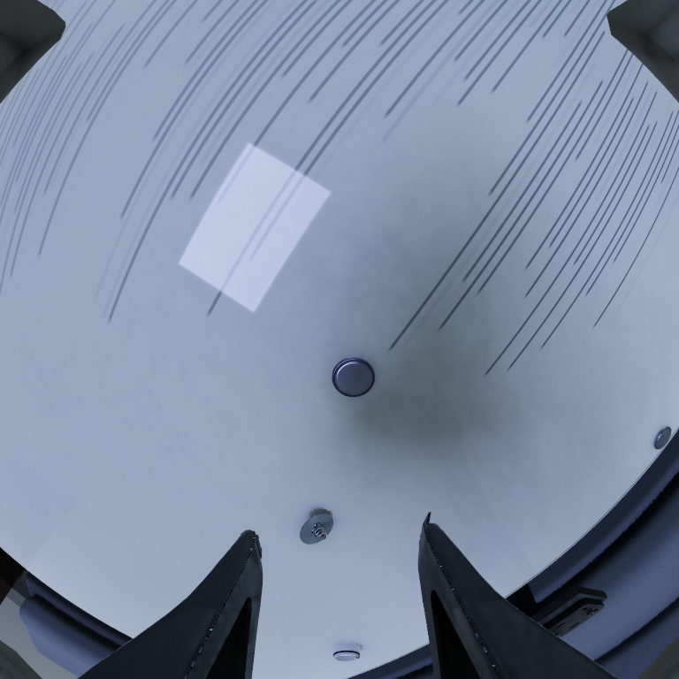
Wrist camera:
Prompt: Depth estimate for the silver button battery at [347, 375], please. Report lengths in cm. A rough figure will do. Return JSON.
Response: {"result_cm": 16}

Prompt: Compute the depth of the thin grey disc at [312, 535] in camera coordinates. Report lengths in cm. A rough figure will do. Return JSON.
Response: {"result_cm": 18}

Prompt: What's the camera depth reading for the point at [30, 578] in cm? A rough figure will do. Return JSON.
Response: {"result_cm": 60}

Prompt: I want the one farther from the camera, the point at [572, 620] or the point at [380, 669]. Return JSON.
Response: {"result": "point at [380, 669]"}

Prompt: How far is the point at [539, 627] from me, looking through this camera in cm? A rough figure will do. Return JSON.
Response: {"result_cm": 4}

Prompt: the point at [576, 602] or the point at [422, 590] nearer to camera
Return JSON.
Response: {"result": "point at [422, 590]"}

Prompt: Camera distance of the point at [241, 639] in cm? A rough figure will do. Return JSON.
Response: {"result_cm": 7}

